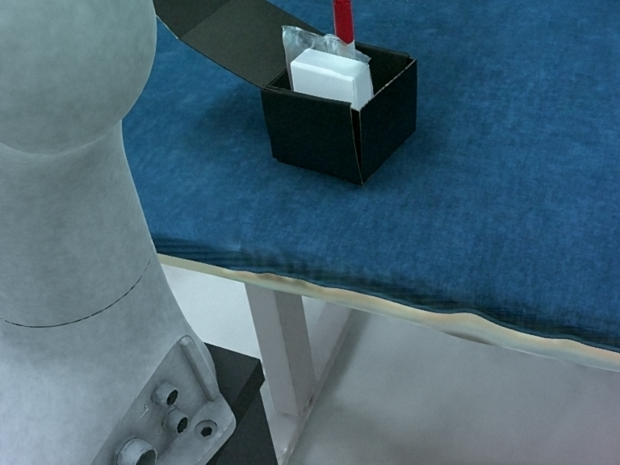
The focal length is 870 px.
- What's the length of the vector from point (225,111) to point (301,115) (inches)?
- I'd say 6.4in.
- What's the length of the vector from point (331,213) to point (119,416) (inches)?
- I'd say 12.6in.
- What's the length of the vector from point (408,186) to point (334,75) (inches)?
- I'd say 4.9in.
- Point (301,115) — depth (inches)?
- 31.3in or so.
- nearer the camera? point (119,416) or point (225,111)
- Point (119,416) is closest.
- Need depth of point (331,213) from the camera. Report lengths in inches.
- Its depth is about 31.3in.
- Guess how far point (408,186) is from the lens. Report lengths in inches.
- It's roughly 31.9in from the lens.
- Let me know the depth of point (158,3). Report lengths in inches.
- 32.7in from the camera.
